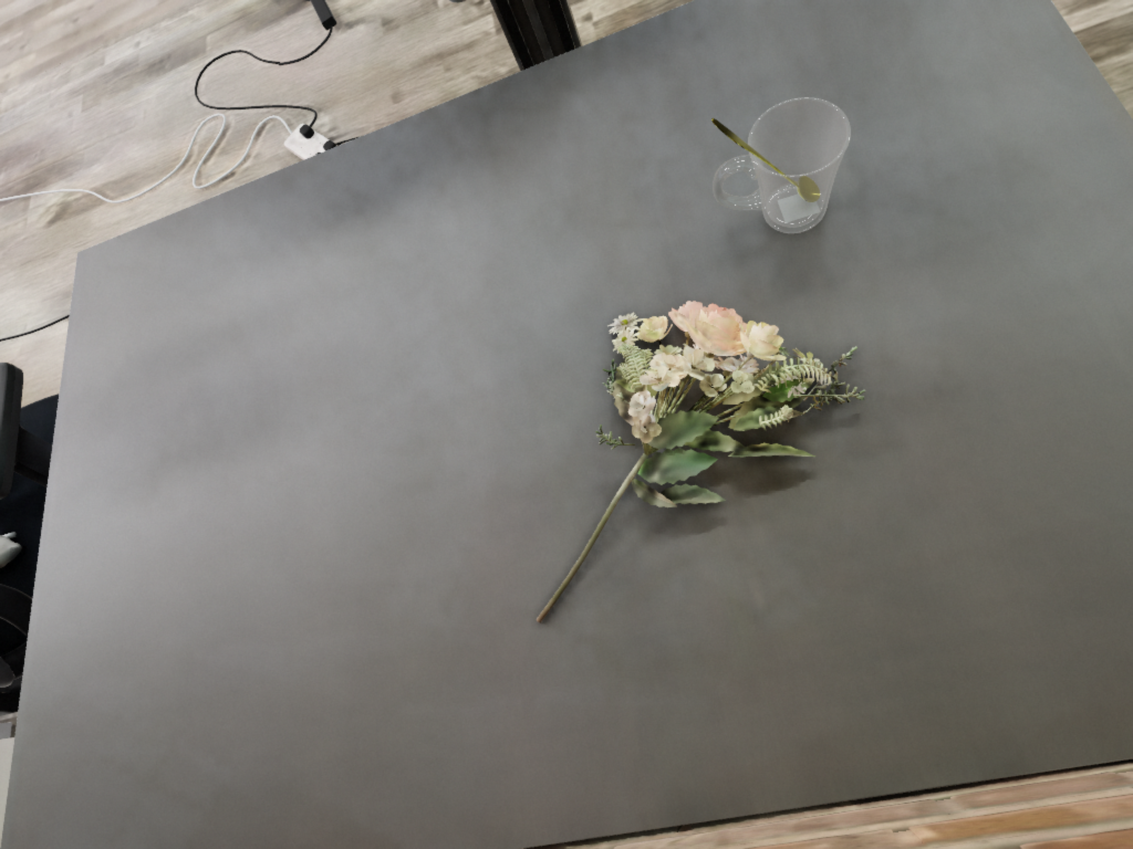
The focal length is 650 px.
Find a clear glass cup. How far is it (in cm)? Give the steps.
Position in the image: (780, 133)
Endpoints: (748, 141), (834, 180)
Span in pixels = √((834 − 748)² + (180 − 141)²) = 94 px
Physical span ≈ 8.1 cm
Distance from the camera = focal length × physical span / span in pixels = 650 × 8.1 / 94 = 56.0 cm
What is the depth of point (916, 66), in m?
0.645
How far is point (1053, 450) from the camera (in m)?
0.506
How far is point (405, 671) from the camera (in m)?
0.601
